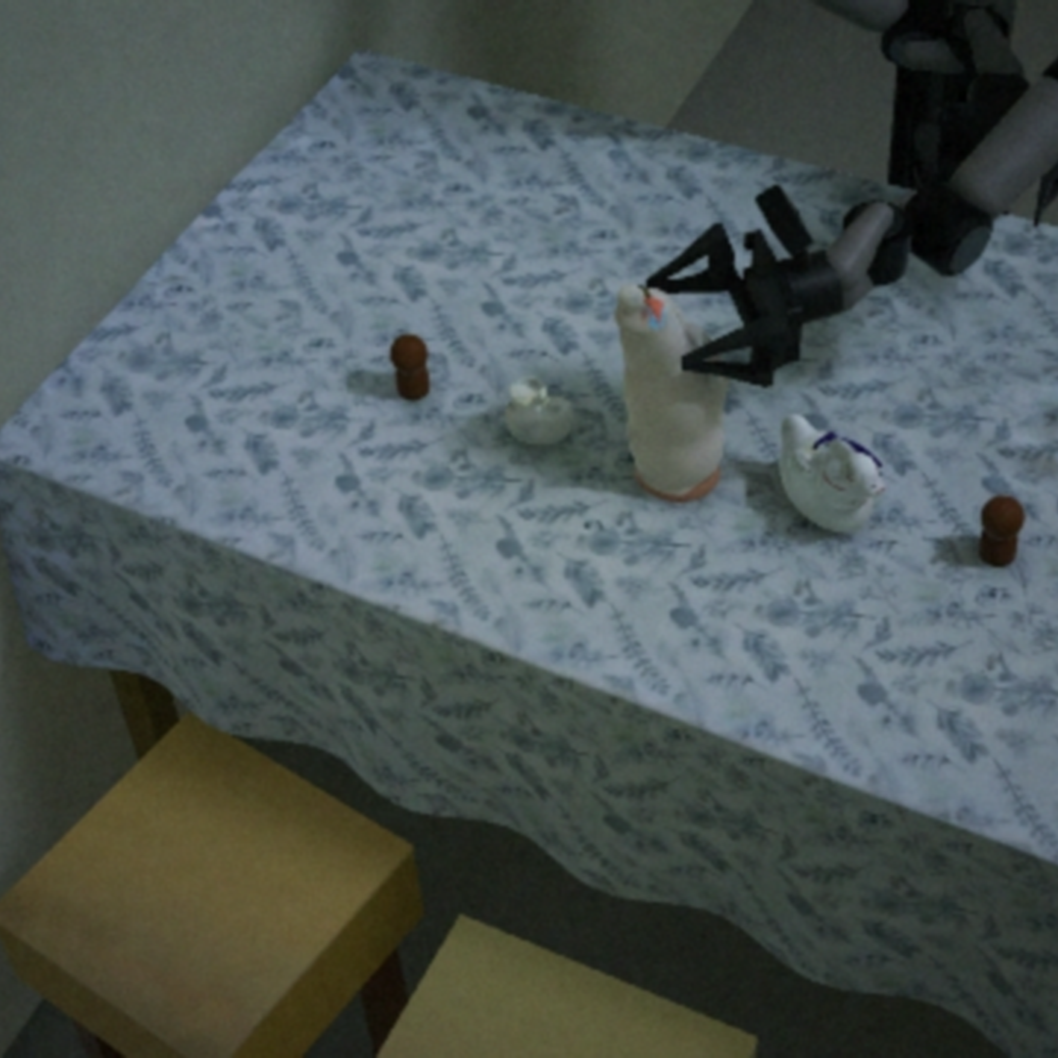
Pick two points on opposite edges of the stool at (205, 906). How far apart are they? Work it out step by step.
Real size: about 31.3 cm
Edges: (100, 801), (326, 1027)
Size in the image = sqrt((326 - 100)^2 + (1027 - 801)^2) = 320 px
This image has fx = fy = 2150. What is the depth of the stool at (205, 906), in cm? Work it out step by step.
Distance from the camera = focal length * real size / size in the image = 2150 * 31.3 / 320 = 210.3 cm
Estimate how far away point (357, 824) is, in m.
2.07
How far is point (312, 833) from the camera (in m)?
2.07
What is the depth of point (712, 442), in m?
1.85
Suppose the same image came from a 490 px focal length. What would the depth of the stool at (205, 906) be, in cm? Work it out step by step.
Distance from the camera = focal length * real size / size in the image = 490 * 31.3 / 320 = 47.9 cm
